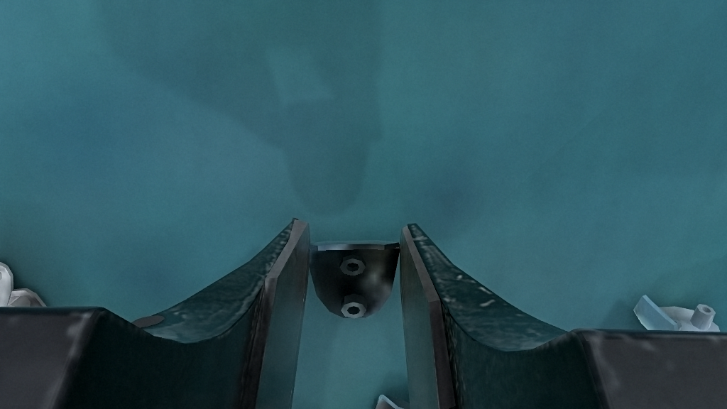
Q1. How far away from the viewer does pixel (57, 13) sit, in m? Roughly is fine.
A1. 0.15

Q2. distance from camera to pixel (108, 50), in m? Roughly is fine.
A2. 0.15

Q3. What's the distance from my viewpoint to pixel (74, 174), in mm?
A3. 167

